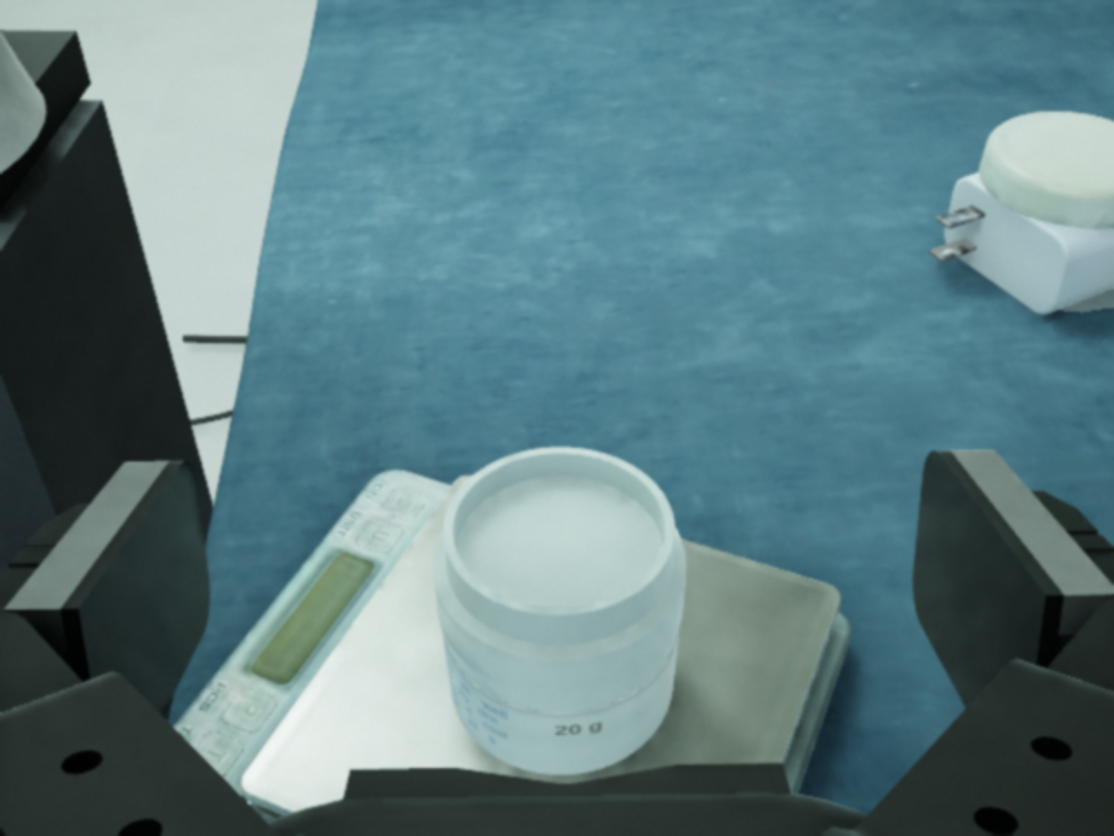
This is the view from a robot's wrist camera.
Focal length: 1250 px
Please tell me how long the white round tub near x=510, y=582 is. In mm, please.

65 mm.

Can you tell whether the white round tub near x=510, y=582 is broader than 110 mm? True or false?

false

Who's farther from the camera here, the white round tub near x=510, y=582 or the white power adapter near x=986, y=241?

The white power adapter, by depth.

